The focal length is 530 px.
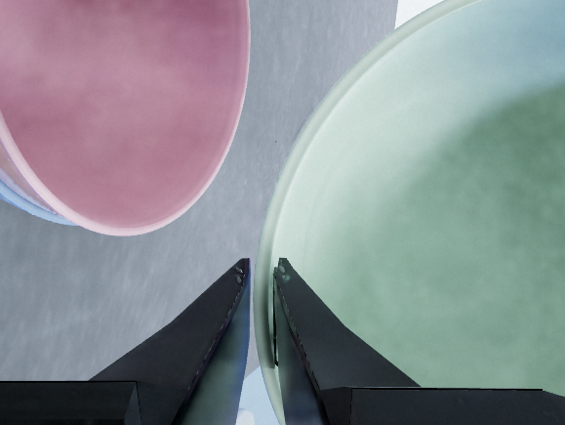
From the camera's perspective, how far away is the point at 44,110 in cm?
23.6

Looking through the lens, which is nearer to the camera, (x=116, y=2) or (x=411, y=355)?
(x=411, y=355)

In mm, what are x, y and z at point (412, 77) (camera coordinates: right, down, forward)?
(39, -40, 158)

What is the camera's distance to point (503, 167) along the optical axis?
19.0cm

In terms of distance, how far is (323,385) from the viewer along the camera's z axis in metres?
0.079

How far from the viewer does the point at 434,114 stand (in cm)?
17.7

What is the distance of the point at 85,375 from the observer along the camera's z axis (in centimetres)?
33.0

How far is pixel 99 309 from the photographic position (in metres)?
0.331

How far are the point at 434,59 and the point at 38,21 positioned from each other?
0.568 ft

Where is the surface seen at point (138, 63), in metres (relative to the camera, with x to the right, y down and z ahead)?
(-0.073, -0.075, 0.265)

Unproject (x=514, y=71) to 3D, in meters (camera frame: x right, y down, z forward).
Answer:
(0.072, -0.043, 0.164)

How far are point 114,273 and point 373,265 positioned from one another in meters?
0.204

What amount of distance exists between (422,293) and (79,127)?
0.559 feet

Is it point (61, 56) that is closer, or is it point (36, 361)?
point (61, 56)

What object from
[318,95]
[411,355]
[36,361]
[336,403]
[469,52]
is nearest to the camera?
[336,403]

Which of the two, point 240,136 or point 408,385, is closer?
point 408,385

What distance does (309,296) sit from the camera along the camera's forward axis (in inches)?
4.29

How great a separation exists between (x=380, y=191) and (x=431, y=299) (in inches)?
1.80

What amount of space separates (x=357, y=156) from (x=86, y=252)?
0.201 meters

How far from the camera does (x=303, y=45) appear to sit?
54.8 centimetres

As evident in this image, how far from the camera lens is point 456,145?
0.187 metres

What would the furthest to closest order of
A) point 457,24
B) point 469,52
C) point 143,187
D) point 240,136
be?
point 240,136, point 143,187, point 469,52, point 457,24

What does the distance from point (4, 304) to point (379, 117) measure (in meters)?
0.211
